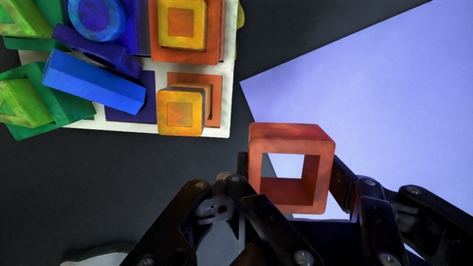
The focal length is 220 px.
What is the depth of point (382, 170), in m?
0.266
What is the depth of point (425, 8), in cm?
21.2
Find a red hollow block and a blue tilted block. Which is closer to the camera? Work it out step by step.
Red hollow block: pixel (312, 190), depth: about 15.5 cm
Blue tilted block: pixel (110, 85), depth: about 19.5 cm
Comparison: 15.5 < 19.5
Answer: red hollow block
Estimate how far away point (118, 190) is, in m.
0.283
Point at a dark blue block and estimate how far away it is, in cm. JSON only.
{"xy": [100, 56], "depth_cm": 17.7}
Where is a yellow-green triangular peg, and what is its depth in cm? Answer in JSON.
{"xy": [13, 110], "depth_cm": 17.2}
